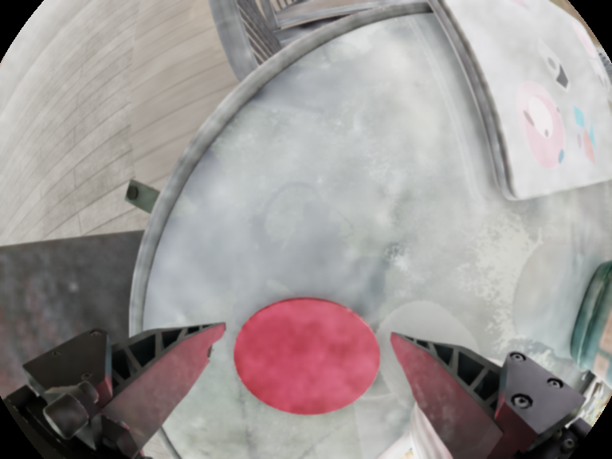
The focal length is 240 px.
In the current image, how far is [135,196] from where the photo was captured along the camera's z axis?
733 millimetres

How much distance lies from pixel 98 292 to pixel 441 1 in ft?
1.183

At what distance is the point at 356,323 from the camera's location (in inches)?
4.84

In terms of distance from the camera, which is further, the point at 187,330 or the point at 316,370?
the point at 316,370

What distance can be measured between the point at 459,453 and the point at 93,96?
178.3 cm

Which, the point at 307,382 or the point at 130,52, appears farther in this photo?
the point at 130,52

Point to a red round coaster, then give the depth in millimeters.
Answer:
(309, 378), 126 millimeters

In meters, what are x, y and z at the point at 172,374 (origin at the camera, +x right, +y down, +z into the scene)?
(-0.044, 0.048, 0.061)

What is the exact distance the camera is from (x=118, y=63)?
854 mm

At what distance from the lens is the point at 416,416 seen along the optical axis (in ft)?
0.334

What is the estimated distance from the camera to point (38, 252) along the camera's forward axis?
0.105 m

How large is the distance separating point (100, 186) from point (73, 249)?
115.4cm

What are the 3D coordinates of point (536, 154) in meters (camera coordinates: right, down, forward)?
(0.141, -0.046, 0.093)

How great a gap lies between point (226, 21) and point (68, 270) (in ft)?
0.960

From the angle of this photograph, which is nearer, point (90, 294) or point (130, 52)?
point (90, 294)

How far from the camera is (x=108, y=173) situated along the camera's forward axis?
0.890 metres

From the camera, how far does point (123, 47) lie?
846 millimetres

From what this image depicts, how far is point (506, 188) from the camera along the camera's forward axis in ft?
0.336
